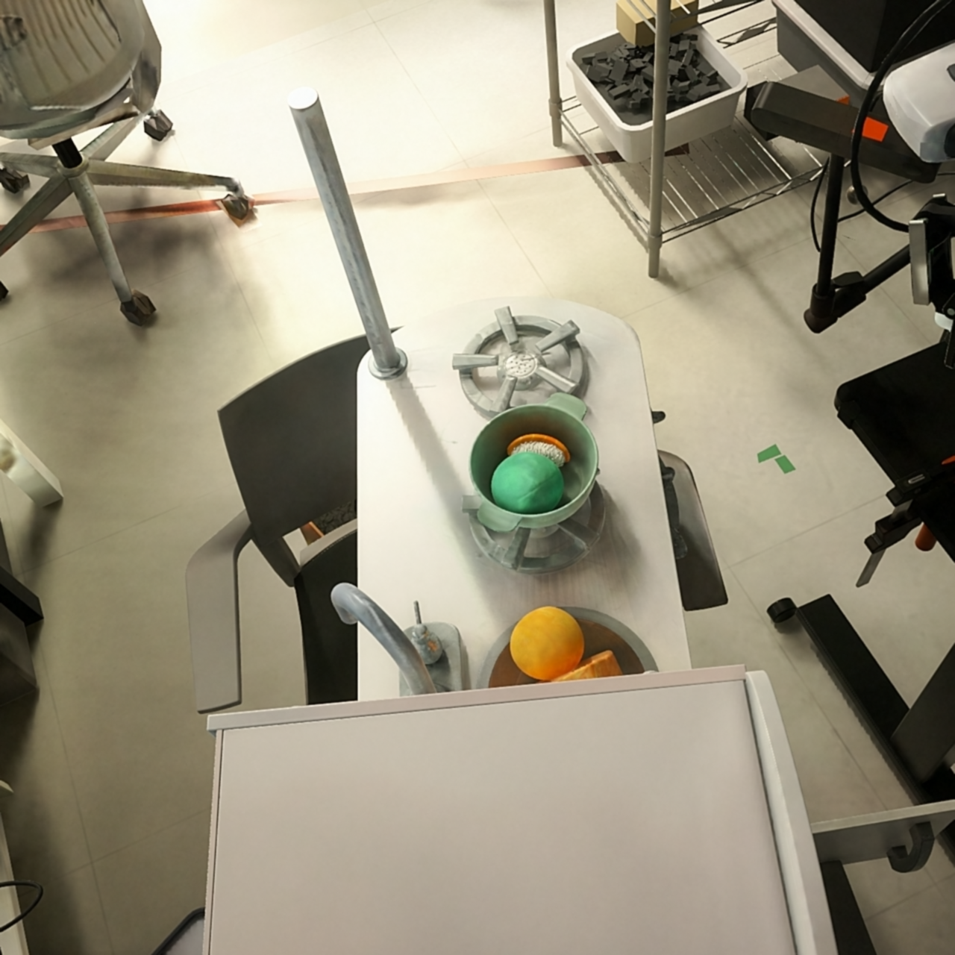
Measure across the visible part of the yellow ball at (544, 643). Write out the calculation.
True span: about 6.5 cm
Opposite edges: (514, 659), (579, 627)
Apparent span = sqrt((579 - 514)^2 + (659 - 627)^2) = 72 px
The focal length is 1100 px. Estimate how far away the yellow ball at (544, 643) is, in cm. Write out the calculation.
Distance from the camera = focal length * true span / apparent span = 1100 * 6.5 / 72 = 99.3 cm
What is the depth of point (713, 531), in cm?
202.2
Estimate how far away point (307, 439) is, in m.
1.355
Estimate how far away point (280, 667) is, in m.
1.976
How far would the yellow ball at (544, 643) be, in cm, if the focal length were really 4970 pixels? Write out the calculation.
Distance from the camera = focal length * true span / apparent span = 4970 * 6.5 / 72 = 448.7 cm
